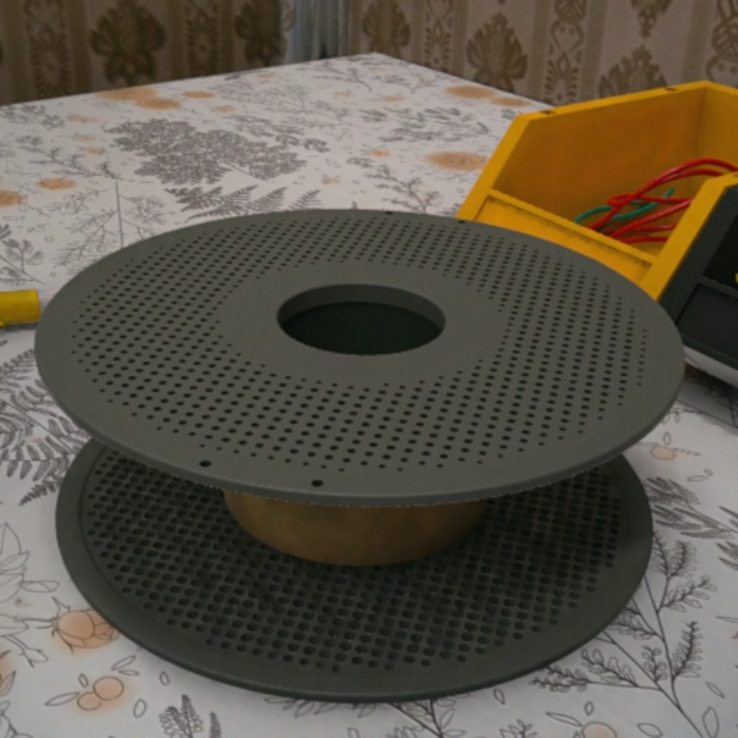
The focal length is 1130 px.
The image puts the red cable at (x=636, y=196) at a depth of 504 millimeters.
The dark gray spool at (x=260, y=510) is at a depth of 352 millimeters.
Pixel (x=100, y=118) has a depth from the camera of 789 millimeters.
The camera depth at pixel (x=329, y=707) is 301 millimeters.
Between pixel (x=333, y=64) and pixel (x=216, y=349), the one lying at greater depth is pixel (x=333, y=64).
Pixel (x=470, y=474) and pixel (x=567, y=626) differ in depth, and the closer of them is pixel (x=470, y=474).
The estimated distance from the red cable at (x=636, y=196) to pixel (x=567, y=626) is 241 millimeters.
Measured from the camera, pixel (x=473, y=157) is 737 millimeters away.
